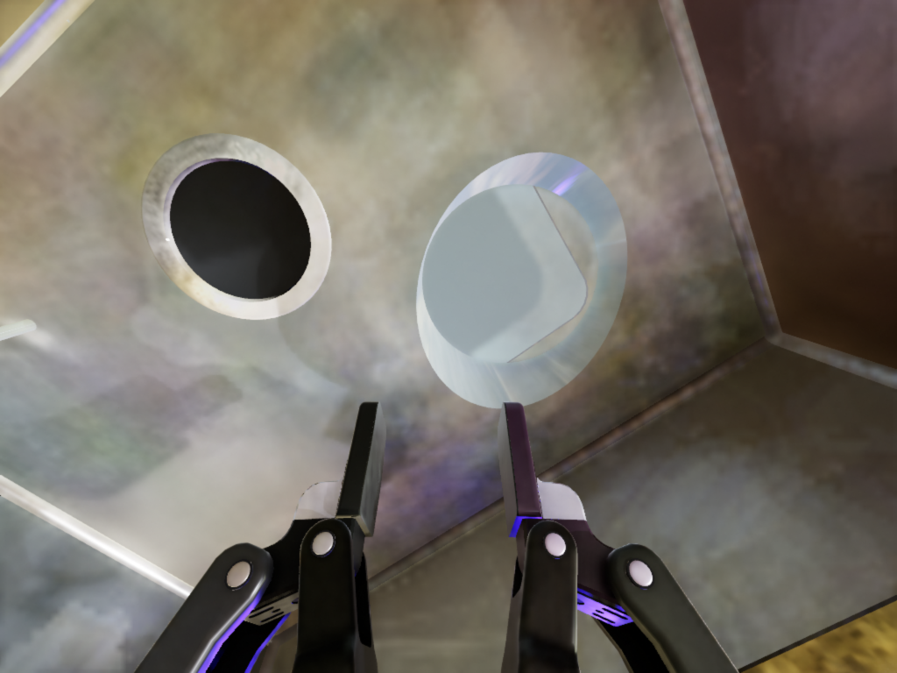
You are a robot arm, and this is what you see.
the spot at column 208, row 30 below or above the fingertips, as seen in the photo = Above.
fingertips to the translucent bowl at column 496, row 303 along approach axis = 0.11 m.
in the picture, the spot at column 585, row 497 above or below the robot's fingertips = Below.
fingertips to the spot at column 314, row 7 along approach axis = 0.16 m.
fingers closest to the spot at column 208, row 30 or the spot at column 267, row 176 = The spot at column 267, row 176.
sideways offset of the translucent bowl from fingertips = Right by 0.03 m.
